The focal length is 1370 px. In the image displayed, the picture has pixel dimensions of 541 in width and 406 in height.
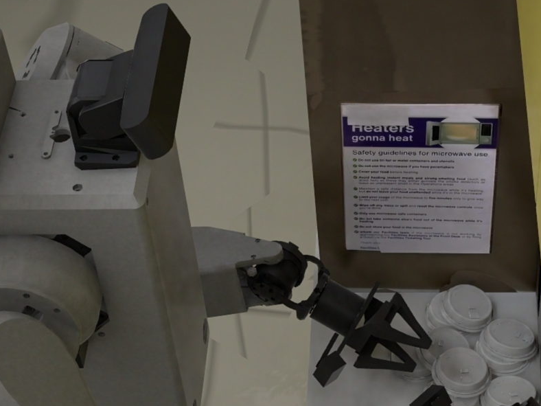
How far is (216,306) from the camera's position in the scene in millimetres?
1811

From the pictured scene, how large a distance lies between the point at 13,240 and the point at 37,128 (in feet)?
0.389

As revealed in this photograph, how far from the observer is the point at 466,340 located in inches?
77.92

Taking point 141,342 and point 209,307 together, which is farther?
point 209,307

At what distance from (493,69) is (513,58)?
0.099 feet

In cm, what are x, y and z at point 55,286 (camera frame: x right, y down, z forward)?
(-20.7, 8.1, 132.2)

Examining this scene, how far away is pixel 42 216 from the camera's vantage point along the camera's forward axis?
1311 mm

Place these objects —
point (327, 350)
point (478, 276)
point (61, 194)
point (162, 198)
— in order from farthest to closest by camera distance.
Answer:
point (478, 276)
point (327, 350)
point (162, 198)
point (61, 194)

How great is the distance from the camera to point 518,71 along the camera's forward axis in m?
1.741

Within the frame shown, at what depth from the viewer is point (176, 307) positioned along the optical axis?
1.472 metres

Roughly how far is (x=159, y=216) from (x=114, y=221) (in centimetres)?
7.6

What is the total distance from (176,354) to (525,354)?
0.672 meters

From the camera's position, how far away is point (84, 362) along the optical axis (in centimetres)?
143.0

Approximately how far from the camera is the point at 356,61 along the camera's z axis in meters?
1.747

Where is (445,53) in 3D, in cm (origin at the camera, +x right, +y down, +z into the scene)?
(22.1, -18.9, 172.7)

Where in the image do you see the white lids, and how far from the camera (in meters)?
(465, 314), 2.000 meters

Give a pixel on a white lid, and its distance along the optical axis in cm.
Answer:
(504, 345), 194.7 cm

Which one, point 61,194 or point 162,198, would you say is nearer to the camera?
point 61,194

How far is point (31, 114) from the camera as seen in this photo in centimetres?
138.5
